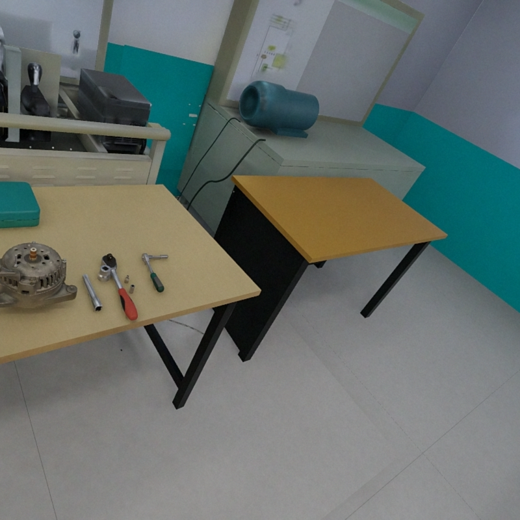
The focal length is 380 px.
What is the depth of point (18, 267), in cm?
81.6
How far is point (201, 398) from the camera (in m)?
1.728
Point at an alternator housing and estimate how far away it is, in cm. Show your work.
Location: (9, 275)
Edges: (4, 254), (59, 283)
Apparent size = sqrt((59 - 4)^2 + (283 - 254)^2) = 62 px
Physical size: about 13.0 cm
Distance from the camera = focal length * physical size / apparent size = 380 * 13.0 / 62 = 79.7 cm
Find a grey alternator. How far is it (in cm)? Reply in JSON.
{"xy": [13, 297], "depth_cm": 83.1}
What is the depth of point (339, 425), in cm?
186.0
